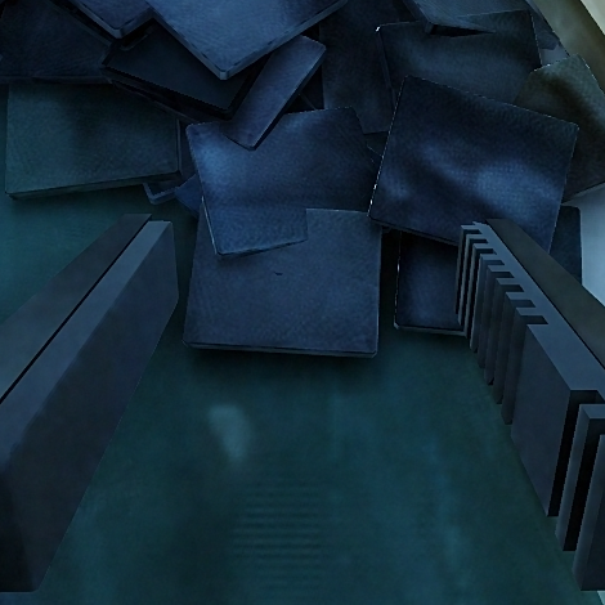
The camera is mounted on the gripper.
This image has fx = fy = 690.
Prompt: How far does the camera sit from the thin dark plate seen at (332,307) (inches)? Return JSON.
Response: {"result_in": 4.4}

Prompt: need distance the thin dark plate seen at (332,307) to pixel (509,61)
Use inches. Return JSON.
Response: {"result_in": 2.2}

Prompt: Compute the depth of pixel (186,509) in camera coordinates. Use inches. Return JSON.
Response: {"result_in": 4.1}

